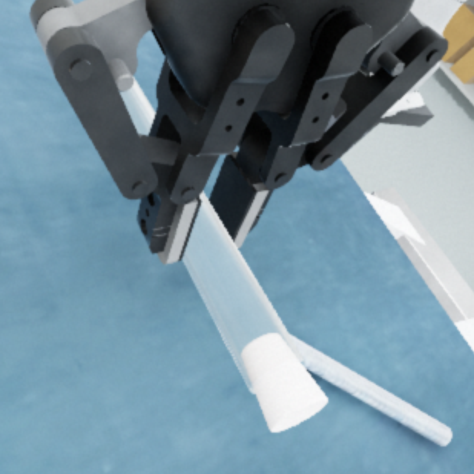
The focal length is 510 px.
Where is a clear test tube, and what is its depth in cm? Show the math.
Pixel: (260, 327)
Opposite edges: (207, 307), (256, 277)
Size in the image = √((256 - 207)² + (307 - 277)²) = 57 px
True size ≈ 2.0 cm
Depth = focal length × true size / size in the image = 510 × 2.0 / 57 = 17.9 cm
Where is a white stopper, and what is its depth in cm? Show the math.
Pixel: (287, 390)
Opposite edges: (262, 409), (315, 382)
Size in the image = √((315 - 262)² + (409 - 382)²) = 59 px
True size ≈ 1.9 cm
Depth = focal length × true size / size in the image = 510 × 1.9 / 59 = 16.4 cm
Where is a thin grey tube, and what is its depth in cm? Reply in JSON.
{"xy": [395, 405], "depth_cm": 34.2}
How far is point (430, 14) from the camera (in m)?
0.543
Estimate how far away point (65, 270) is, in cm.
29.0
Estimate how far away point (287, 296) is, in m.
0.372
